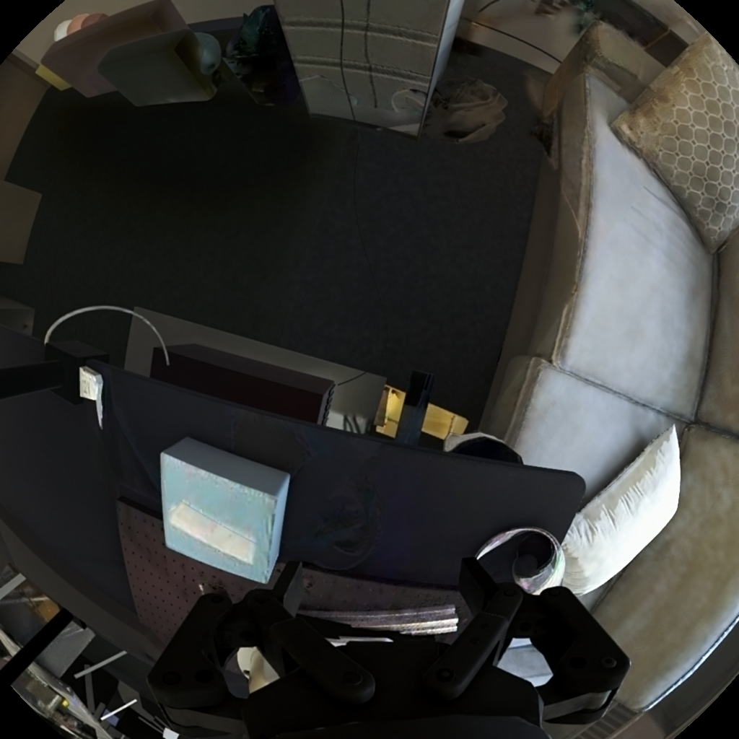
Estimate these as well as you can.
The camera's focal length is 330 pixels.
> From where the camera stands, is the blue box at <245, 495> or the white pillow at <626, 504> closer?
the blue box
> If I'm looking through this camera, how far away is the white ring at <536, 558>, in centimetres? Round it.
27 centimetres
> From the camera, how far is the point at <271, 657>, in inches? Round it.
3 inches
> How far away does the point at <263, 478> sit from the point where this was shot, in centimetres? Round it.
27 centimetres
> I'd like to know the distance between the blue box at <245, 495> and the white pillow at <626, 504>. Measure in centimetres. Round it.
76 centimetres
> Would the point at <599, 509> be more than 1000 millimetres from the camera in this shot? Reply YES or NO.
NO
